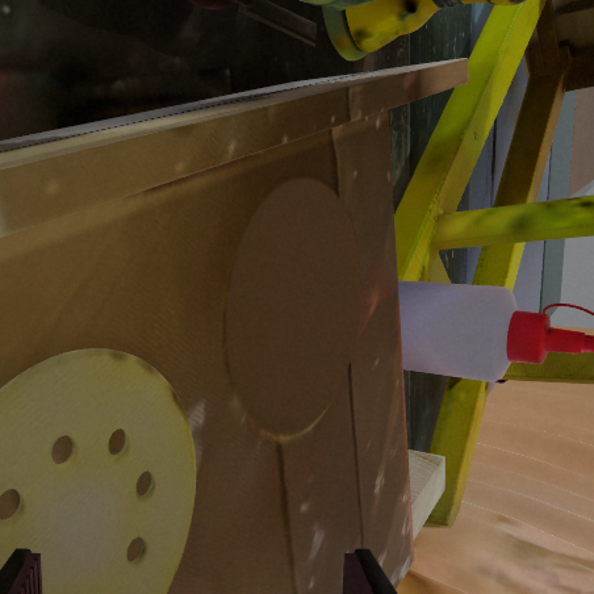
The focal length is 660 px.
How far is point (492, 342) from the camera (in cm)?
39.5
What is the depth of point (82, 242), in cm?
20.8
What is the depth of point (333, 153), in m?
0.329
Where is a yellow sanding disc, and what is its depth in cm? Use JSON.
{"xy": [101, 507], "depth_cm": 22.0}
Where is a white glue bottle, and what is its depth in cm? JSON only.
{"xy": [469, 325], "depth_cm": 40.1}
